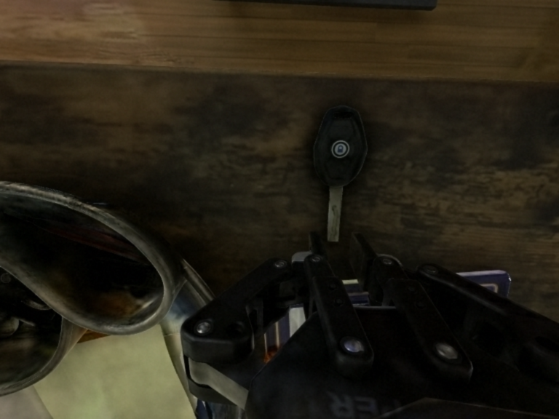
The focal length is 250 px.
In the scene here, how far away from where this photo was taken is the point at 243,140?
0.164 metres

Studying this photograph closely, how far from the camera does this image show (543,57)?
2.736 feet

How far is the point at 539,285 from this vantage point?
0.635 ft

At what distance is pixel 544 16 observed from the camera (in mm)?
804

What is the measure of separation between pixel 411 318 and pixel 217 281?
14.2 cm

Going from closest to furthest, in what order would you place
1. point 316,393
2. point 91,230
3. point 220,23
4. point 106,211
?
1. point 316,393
2. point 106,211
3. point 91,230
4. point 220,23

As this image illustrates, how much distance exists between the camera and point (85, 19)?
79.1cm

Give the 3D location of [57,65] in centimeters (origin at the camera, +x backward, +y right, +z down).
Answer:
(-15.1, -13.4, -8.7)

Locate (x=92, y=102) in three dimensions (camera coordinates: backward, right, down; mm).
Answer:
(-157, -117, -67)

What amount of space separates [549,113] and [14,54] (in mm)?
1298

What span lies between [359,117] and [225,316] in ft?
0.426

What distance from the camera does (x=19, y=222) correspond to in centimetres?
15.6

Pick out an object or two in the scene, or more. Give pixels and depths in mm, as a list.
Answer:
- black car key (341,158): 155 mm

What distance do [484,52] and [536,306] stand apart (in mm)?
988

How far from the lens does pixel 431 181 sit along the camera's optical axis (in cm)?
17.2

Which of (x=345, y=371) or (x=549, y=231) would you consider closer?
(x=345, y=371)

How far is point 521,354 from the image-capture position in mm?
79

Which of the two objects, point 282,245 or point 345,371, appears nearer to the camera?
point 345,371
